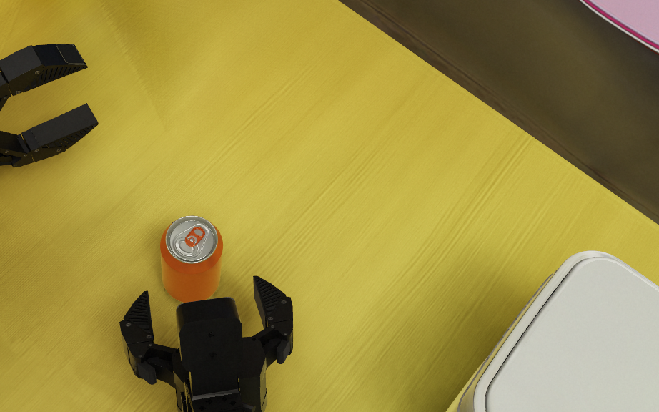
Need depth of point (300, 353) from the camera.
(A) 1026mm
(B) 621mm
A
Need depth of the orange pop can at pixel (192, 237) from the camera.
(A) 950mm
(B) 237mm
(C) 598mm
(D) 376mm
A
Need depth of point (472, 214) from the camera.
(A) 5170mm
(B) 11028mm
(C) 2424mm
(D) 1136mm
D
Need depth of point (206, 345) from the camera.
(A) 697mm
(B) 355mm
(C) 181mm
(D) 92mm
A
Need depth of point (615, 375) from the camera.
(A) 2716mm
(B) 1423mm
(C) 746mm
C
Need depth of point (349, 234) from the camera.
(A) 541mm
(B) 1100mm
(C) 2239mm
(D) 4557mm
B
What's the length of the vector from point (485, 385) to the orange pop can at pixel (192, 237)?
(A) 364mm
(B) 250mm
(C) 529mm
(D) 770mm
A
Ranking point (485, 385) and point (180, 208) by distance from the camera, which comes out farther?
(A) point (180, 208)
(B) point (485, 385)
A
